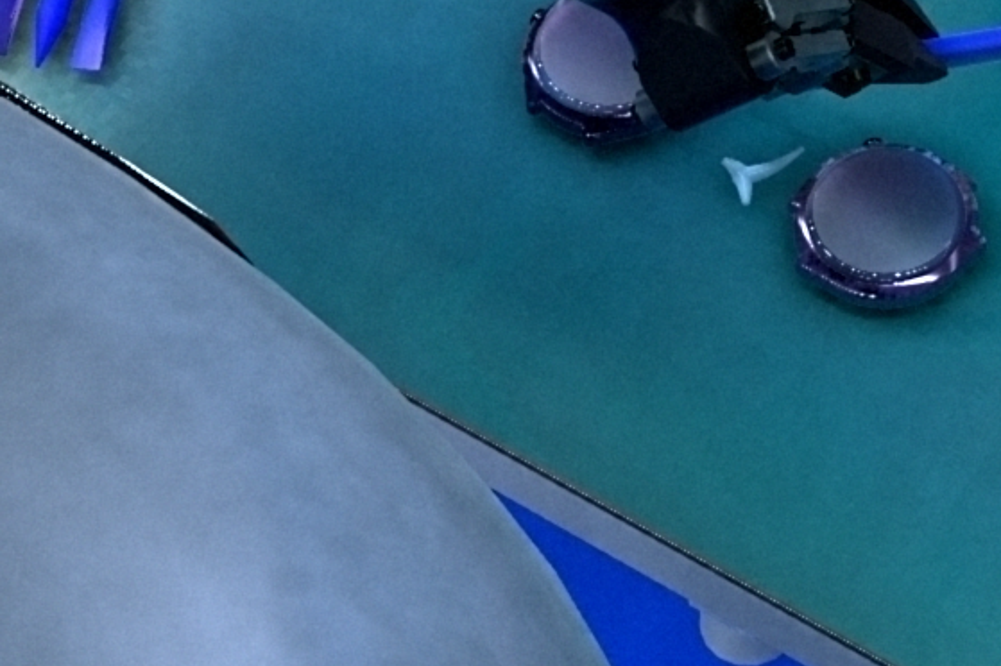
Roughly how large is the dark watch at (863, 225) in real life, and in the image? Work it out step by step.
Physical span ≈ 4.8 cm
Edges: (793, 236), (977, 209)
Span in pixels = sqrt((977 - 793)^2 + (236 - 209)^2) = 186 px
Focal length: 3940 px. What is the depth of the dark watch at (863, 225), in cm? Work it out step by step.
Depth = focal length * physical span / span in pixels = 3940 * 4.8 / 186 = 101.7 cm
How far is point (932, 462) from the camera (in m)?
0.99
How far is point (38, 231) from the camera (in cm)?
38.9
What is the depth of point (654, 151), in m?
1.04
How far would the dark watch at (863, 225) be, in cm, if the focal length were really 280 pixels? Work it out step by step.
Depth = focal length * physical span / span in pixels = 280 * 4.8 / 186 = 7.2 cm
